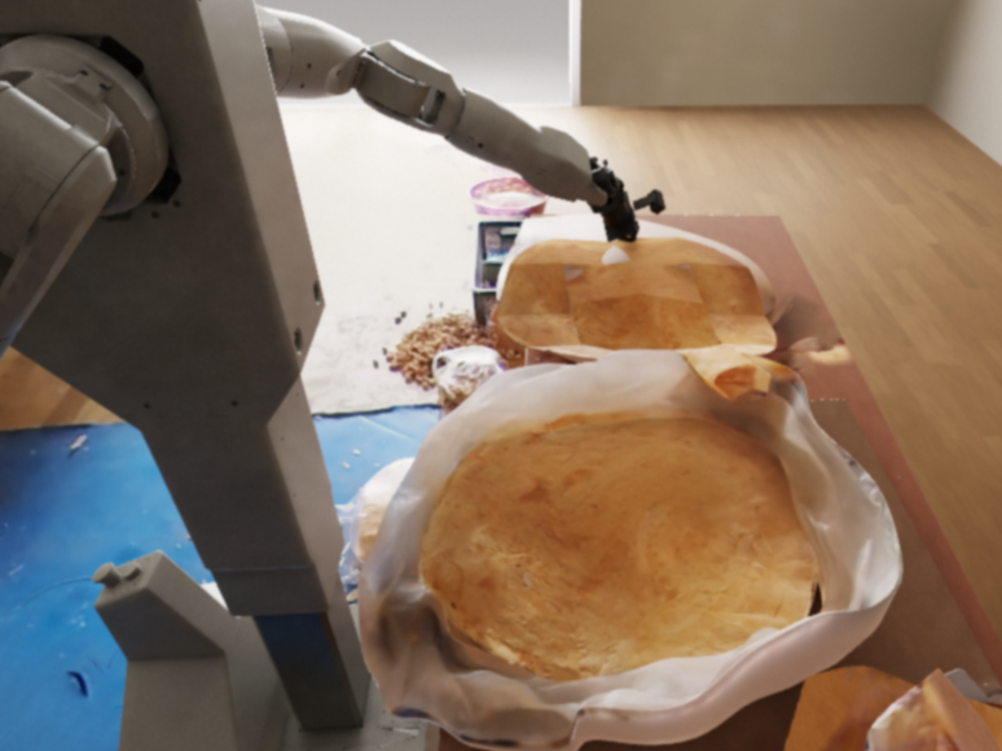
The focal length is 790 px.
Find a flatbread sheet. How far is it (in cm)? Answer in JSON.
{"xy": [650, 284], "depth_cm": 161.2}
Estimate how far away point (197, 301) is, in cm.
88.2
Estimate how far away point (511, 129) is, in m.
1.42
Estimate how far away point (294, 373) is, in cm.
95.7
